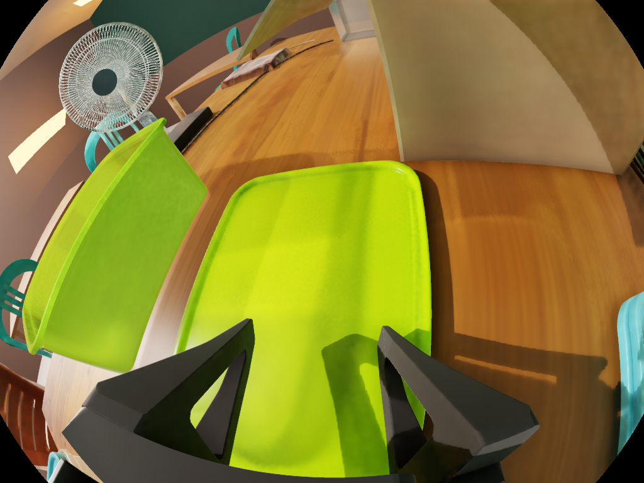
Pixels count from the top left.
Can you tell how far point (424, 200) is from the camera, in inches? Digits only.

6.4

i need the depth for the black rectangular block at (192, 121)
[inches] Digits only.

14.9

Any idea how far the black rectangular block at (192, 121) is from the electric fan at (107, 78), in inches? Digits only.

23.5

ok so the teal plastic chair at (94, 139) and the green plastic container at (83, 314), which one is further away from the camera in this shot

teal plastic chair

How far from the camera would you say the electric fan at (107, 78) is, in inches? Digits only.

19.4

